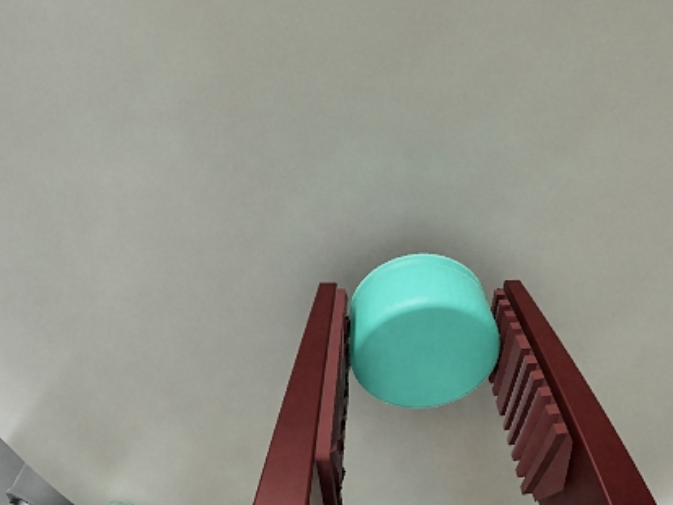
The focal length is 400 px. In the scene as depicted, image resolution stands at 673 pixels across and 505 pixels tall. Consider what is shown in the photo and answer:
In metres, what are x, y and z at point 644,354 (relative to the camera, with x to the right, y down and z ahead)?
(0.113, 0.040, 0.112)

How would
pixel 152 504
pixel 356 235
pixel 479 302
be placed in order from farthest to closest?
1. pixel 152 504
2. pixel 356 235
3. pixel 479 302

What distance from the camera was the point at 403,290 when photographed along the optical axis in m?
0.076

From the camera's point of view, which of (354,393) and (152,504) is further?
(152,504)

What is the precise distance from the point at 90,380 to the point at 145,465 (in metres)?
0.062

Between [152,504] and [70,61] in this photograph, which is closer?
[70,61]

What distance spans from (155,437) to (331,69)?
163mm

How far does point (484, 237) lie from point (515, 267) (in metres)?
0.014

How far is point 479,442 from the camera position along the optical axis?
5.35 inches

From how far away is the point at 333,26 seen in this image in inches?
2.95

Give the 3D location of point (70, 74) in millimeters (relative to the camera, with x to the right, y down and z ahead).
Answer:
(-73, -46, 82)

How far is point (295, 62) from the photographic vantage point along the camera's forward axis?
7.9 cm

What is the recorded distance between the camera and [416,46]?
75mm

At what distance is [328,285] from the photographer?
3.39 inches

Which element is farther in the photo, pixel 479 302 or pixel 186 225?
pixel 186 225

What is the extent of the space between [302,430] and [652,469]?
240 mm

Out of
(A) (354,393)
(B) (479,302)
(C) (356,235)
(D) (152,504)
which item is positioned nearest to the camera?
(B) (479,302)

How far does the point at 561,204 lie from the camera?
8.9 centimetres

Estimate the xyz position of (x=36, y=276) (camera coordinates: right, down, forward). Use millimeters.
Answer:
(-109, 10, 116)

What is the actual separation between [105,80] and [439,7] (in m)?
0.083

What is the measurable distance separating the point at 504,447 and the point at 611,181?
0.367ft

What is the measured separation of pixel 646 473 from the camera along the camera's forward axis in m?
0.157

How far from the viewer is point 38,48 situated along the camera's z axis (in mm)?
79
